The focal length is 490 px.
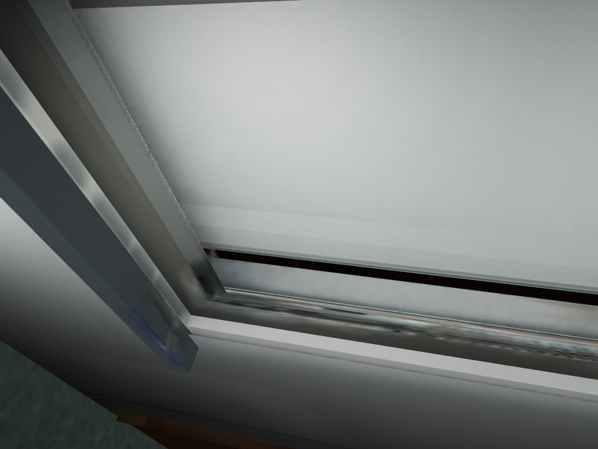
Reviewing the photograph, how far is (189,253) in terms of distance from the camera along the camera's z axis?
0.677m

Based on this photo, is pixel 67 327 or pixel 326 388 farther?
pixel 67 327

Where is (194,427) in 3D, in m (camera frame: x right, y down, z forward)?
(-0.324, 0.630, 1.505)

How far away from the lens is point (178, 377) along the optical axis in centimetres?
107.5

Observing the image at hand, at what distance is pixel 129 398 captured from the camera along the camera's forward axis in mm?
1383

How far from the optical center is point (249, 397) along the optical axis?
1.068 metres

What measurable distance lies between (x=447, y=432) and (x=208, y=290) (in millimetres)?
553

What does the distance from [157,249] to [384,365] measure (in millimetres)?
385

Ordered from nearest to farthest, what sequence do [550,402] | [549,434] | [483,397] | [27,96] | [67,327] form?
[27,96] < [550,402] < [483,397] < [549,434] < [67,327]

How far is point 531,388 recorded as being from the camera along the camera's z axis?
692mm

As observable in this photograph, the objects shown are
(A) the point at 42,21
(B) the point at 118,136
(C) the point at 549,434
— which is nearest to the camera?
(A) the point at 42,21

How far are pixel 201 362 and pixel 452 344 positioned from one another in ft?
1.605

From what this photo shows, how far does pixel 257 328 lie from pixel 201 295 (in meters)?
0.111

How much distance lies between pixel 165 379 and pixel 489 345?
0.746 meters

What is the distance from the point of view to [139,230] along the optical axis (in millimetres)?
630

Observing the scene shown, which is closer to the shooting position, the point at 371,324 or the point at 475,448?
the point at 371,324

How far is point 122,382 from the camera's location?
4.071 ft

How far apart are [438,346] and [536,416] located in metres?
0.220

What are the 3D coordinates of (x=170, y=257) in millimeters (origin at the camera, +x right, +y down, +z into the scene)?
(-178, 46, 672)

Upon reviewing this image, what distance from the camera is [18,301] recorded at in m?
0.901

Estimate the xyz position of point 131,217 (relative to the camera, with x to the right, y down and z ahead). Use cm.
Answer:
(-20.9, -0.9, 60.7)

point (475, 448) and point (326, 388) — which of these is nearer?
point (326, 388)

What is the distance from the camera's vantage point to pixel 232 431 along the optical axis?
4.694 feet
